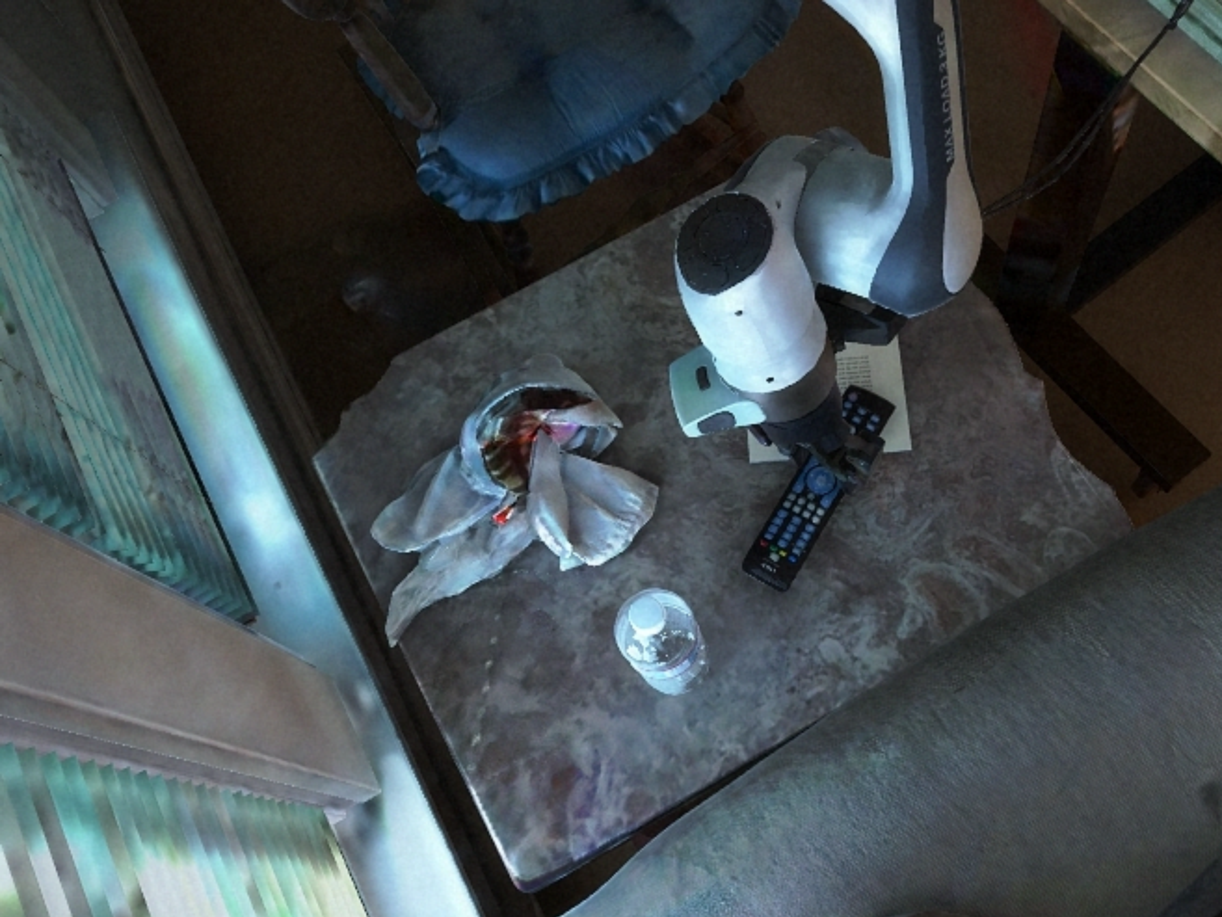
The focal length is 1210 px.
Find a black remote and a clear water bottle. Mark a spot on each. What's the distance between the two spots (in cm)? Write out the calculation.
Black remote: pixel (780, 542), depth ≈ 108.3 cm
Clear water bottle: pixel (681, 648), depth ≈ 95.0 cm
Gap in the image plane ≈ 11.8 cm
Depth gap = 108.3 - 95.0 = 13.3 cm
Distance = √(gap in the image plane² + depth gap²) = √(11.8² + 13.3²) = 17.8 cm
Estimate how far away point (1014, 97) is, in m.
1.897
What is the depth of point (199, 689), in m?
0.841
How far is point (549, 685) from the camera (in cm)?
110.9
